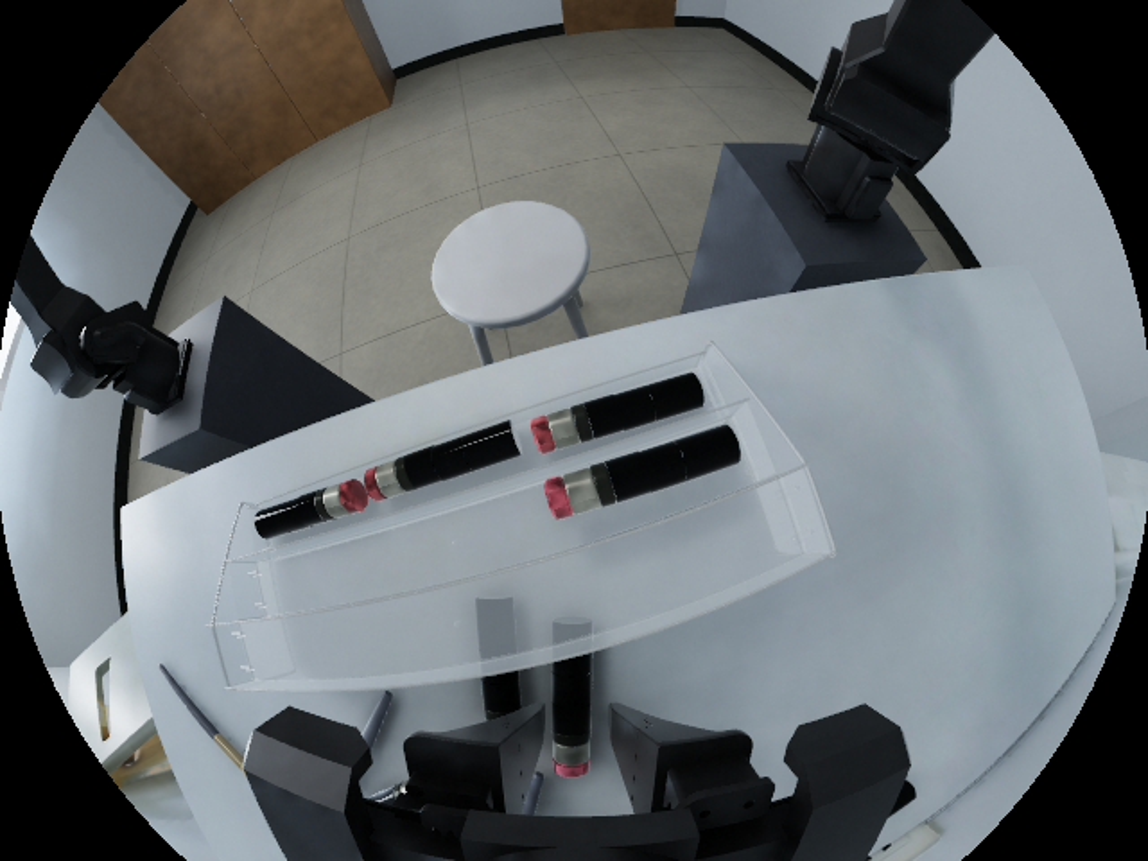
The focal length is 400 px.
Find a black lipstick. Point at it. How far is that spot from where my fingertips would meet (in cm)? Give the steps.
Where the fingertips would meet: pixel (576, 709), depth ≈ 14.7 cm
Black lipstick: pixel (447, 454), depth ≈ 18.0 cm
Ahead = object depth - fingertip depth = 18.0 - 14.7 = 3.3 cm
Right of the fingertips ≈ -6.0 cm
Down from the fingertips ≈ -11.2 cm
Total distance = √(ahead² + right² + down²) = √(3.3² + (-6.0)² + (-11.2)²) = 13.1 cm
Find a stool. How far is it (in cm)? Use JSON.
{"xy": [488, 262], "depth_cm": 71.0}
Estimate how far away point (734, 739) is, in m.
0.082
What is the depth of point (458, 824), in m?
0.062
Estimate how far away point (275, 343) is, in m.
0.351
